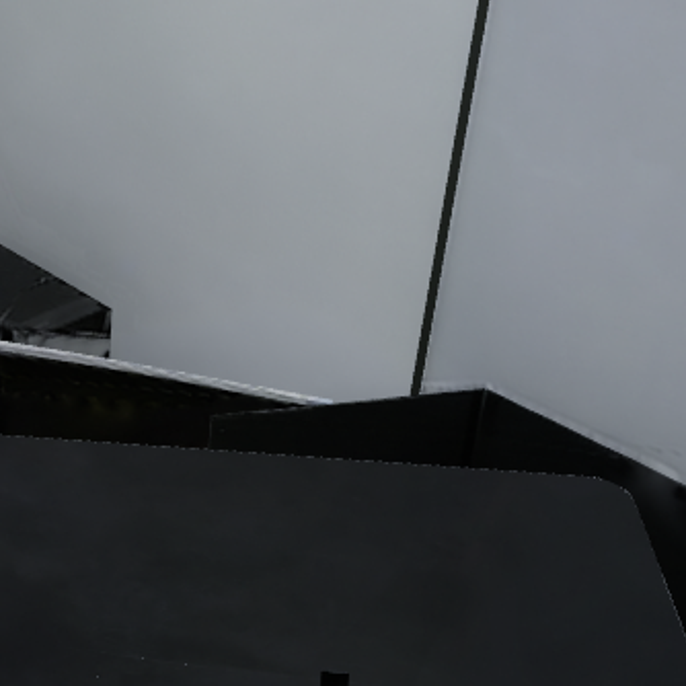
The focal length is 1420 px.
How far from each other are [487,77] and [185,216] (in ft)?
2.329

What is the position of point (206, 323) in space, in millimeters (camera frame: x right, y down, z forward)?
(-253, -36, 2631)

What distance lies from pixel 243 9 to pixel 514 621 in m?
1.178

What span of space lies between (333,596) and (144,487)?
27.9cm

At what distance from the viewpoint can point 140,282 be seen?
8.865 ft

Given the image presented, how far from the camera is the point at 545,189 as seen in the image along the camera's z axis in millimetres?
2093

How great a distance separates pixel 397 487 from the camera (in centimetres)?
176.3

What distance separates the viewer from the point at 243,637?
4.927 ft

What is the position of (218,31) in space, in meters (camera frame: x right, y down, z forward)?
(-0.208, -0.520, 2.363)

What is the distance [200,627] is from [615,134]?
0.931m

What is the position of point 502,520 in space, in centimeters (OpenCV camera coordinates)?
(19.2, 21.4, 173.3)

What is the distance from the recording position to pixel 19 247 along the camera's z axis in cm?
289.0

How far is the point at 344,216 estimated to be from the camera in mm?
2341

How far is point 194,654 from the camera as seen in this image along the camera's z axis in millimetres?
1472

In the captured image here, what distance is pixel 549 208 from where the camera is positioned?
2.100 metres

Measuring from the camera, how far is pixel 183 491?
67.02 inches
